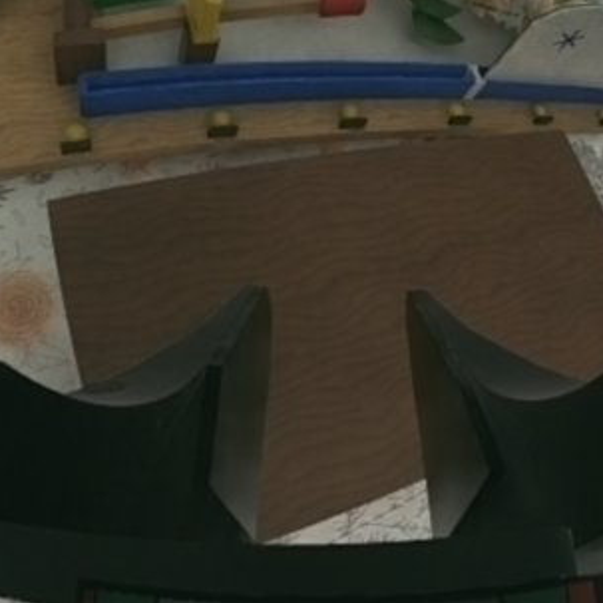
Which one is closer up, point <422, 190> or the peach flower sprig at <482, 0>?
point <422, 190>
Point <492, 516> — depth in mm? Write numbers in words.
seventy-four millimetres
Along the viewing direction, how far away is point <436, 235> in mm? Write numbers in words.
two hundred ninety-two millimetres
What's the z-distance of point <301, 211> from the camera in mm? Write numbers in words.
two hundred seventy-four millimetres
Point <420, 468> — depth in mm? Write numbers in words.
two hundred forty-eight millimetres
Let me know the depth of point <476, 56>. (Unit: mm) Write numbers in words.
four hundred sixty-three millimetres
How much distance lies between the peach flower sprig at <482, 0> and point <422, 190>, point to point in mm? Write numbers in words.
two hundred ninety-six millimetres
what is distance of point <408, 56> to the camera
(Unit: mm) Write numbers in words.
four hundred thirty-seven millimetres
